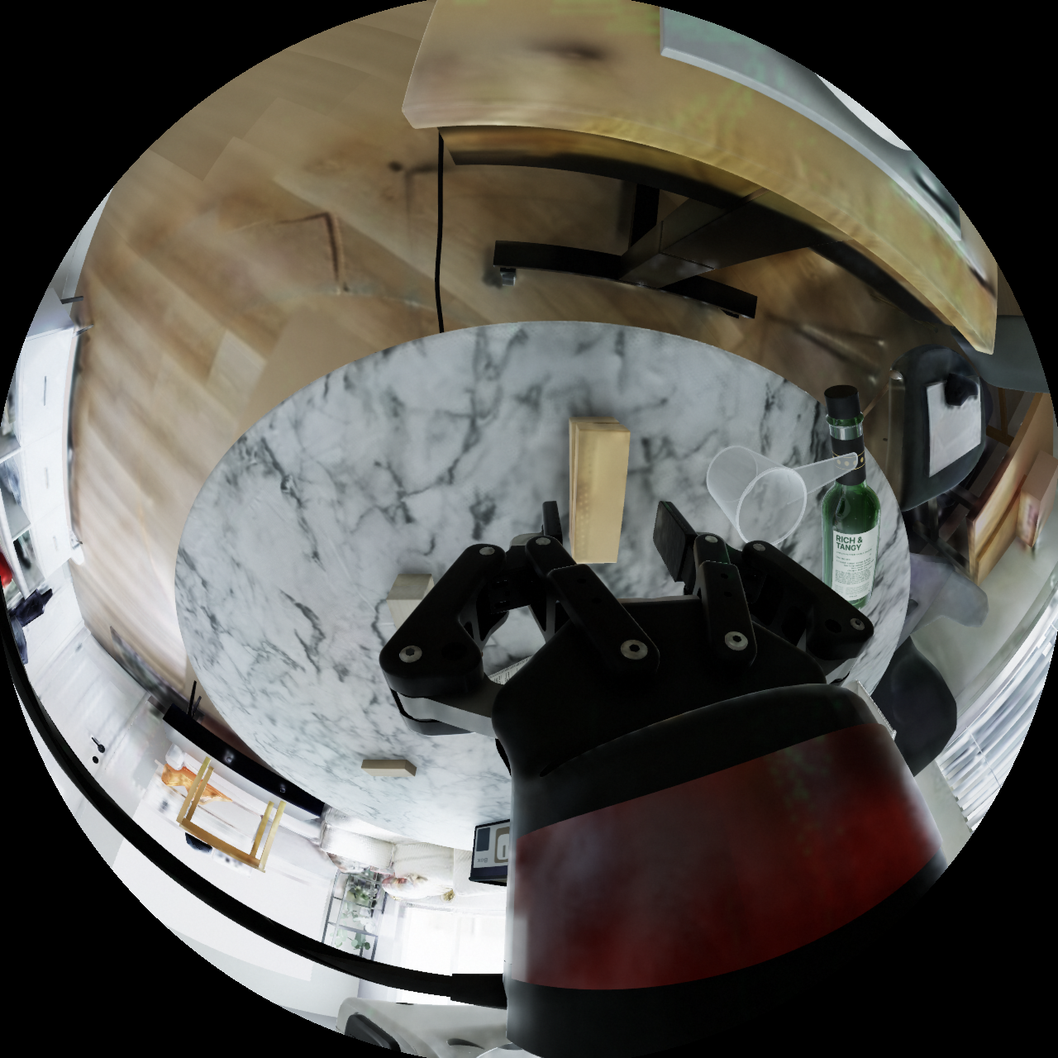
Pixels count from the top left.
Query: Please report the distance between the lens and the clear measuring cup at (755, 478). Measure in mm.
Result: The depth is 156 mm.
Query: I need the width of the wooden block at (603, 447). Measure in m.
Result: Approximately 0.026 m.
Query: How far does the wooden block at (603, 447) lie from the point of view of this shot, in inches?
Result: The camera is 6.8 in from the wooden block at (603, 447).
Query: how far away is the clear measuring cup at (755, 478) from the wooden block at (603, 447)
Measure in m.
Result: 0.077 m or so.
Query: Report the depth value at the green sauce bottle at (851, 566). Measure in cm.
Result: Close to 19.0 cm.
